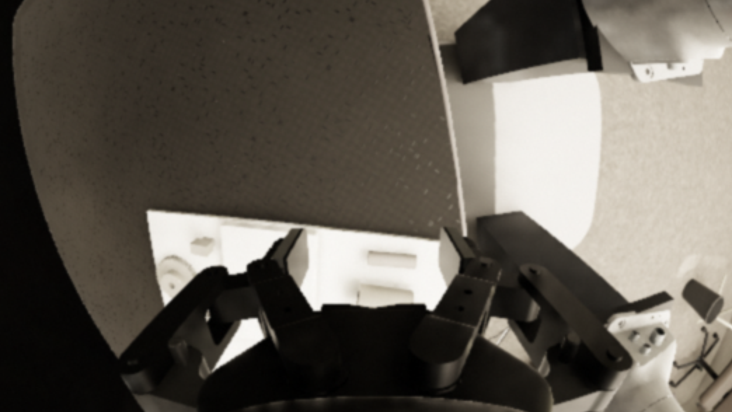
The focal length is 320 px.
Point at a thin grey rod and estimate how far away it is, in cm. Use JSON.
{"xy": [373, 258], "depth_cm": 31.7}
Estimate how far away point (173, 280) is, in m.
0.319
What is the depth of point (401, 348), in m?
0.074
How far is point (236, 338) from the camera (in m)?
0.379
